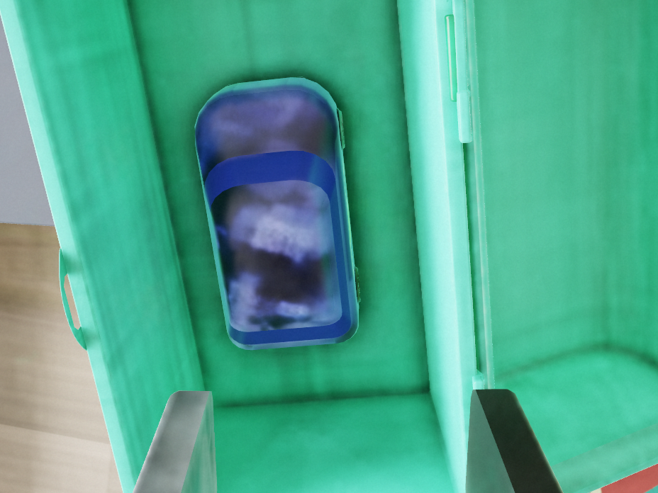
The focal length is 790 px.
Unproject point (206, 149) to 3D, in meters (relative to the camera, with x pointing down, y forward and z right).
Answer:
(-0.023, 0.189, -0.029)

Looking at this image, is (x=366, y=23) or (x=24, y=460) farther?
(x=24, y=460)

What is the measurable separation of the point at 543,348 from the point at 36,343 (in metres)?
1.244

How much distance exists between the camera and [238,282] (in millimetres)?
191

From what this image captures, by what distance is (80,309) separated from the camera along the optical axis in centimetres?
16.2

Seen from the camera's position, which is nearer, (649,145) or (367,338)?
(649,145)

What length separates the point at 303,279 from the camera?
18.9 centimetres

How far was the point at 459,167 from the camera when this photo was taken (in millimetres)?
148

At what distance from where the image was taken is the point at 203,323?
0.743ft

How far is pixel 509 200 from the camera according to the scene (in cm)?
20.0

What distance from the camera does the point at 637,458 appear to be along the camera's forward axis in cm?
19.6

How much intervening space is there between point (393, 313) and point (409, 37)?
0.264 ft

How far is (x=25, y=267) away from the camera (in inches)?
50.19

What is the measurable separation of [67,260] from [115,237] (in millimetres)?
20

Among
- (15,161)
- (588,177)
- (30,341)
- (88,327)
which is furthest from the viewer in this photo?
(30,341)

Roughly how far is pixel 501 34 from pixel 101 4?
0.093 metres

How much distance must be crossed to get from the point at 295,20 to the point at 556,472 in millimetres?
127

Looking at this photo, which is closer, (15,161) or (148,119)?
(148,119)

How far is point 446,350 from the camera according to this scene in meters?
0.180

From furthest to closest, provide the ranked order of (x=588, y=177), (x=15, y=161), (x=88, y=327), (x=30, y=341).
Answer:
(x=30, y=341) > (x=15, y=161) > (x=588, y=177) > (x=88, y=327)

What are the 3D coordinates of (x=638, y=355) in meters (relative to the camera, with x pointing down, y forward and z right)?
(0.031, 0.221, 0.086)

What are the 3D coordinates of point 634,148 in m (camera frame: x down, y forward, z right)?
(-0.025, 0.201, 0.077)

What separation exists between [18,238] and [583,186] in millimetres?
1193
